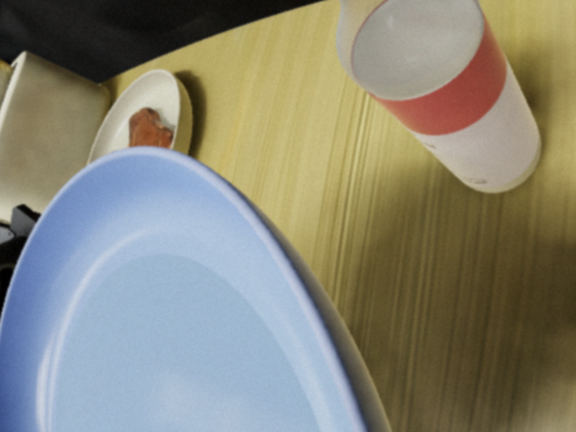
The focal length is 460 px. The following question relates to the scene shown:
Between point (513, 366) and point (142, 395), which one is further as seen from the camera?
point (513, 366)

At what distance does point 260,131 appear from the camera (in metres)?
0.431

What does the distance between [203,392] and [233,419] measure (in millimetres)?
14

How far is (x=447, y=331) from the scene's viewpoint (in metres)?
0.271

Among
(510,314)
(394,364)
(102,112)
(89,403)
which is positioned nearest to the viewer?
(89,403)

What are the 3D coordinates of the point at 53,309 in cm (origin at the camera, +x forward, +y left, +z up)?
(19.6, 11.1, -4.1)

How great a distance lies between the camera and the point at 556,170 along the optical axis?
0.249 metres

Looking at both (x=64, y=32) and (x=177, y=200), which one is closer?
(x=177, y=200)

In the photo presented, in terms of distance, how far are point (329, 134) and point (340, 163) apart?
3.0cm

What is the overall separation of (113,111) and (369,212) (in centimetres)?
42.2

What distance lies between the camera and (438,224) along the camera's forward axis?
293 mm

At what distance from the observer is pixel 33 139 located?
0.573 meters

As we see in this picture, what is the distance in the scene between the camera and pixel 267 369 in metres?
0.115

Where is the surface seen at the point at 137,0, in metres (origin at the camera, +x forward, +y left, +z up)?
(0.665, 0.254, 0.334)

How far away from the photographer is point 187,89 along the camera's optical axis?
1.774 feet

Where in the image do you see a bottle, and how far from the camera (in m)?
[411,48], 0.154 m

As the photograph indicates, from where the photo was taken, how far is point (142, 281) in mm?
160

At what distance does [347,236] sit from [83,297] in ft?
0.662
